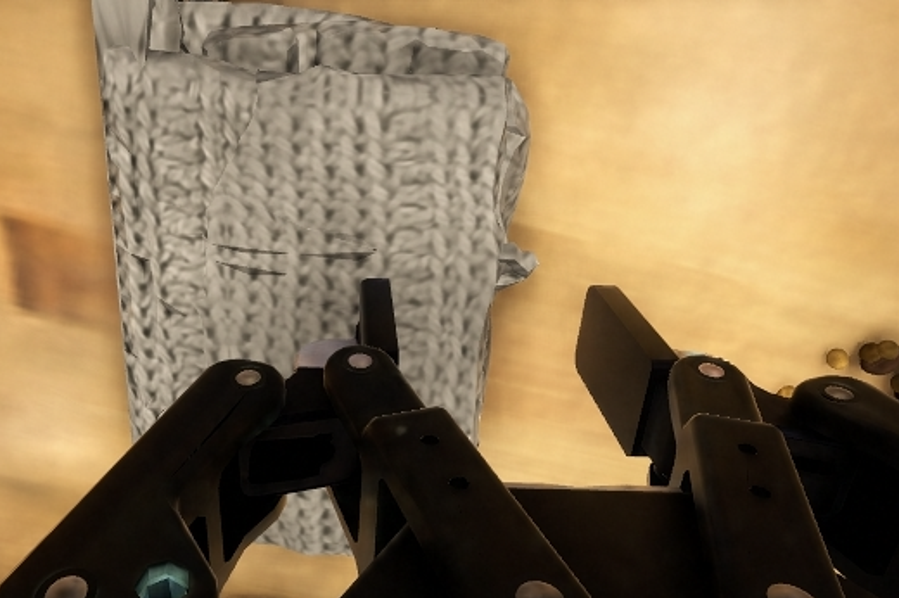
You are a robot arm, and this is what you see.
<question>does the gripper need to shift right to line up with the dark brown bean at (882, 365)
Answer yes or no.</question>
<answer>yes</answer>
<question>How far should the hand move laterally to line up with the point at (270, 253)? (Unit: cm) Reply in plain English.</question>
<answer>Measured sideways from the fingers, the position of the point at (270, 253) is 5.0 centimeters to the left.</answer>
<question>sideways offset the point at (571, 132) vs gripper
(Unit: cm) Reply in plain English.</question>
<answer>Measured left/right from the fingertips, the point at (571, 132) sits 2.2 centimeters to the right.</answer>
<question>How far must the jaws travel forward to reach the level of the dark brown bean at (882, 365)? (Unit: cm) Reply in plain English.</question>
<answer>In the gripper's forward direction, the gap from the tips to the dark brown bean at (882, 365) measures 1.5 centimeters.</answer>
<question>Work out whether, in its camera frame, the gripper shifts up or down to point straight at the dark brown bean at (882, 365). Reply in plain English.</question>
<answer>To point right at the dark brown bean at (882, 365), the image-frame shift for the gripper is down.</answer>
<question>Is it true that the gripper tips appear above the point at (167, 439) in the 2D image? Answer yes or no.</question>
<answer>Yes.</answer>
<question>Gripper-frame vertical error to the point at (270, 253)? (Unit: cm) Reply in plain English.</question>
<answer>To line the gripper up with the point at (270, 253) in its own frame, it must move 1.1 centimeters up.</answer>
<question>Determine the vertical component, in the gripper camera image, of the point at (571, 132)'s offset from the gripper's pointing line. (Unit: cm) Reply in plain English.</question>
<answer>The gripper's vertical error to the point at (571, 132), expressed in its own frame, is 3.7 centimeters up.</answer>
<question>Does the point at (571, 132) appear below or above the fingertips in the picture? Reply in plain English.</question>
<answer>The point at (571, 132) appears above the fingertips in the picture.</answer>
